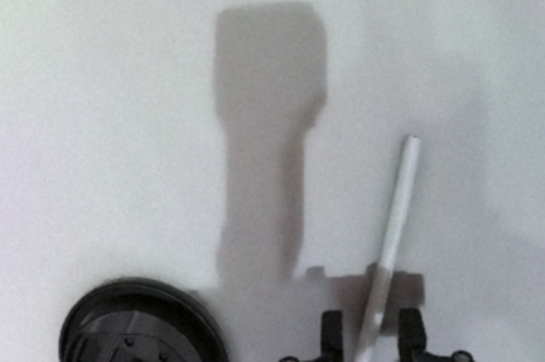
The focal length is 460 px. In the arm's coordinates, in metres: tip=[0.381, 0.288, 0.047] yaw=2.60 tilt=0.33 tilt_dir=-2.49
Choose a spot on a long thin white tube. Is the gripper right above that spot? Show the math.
Long thin white tube: at (399, 199)
Spot straight below the gripper: (352, 295)
Error right in the image ≈ 0.021 m
Error up in the image ≈ 0.045 m
Image right, in the arm's axes = (cos(yaw), sin(yaw)) = (cos(2.60), sin(2.60)) = (-0.857, 0.516)
Image up, in the arm's axes = (-sin(yaw), cos(yaw)) = (-0.516, -0.857)
Move = error right * image right + error up * image up = 0.021 * (-0.857, 0.516) + 0.045 * (-0.516, -0.857) = (-0.041, -0.028) m
Target = tip + move = (0.381, 0.288) + (-0.041, -0.028) = (0.340, 0.260) m
Distance to move = sqrt((-0.041)^2 + (-0.028)^2) = 0.050 m
Lined up (within 0.02 m)? 0.050 >= 0.02, so no
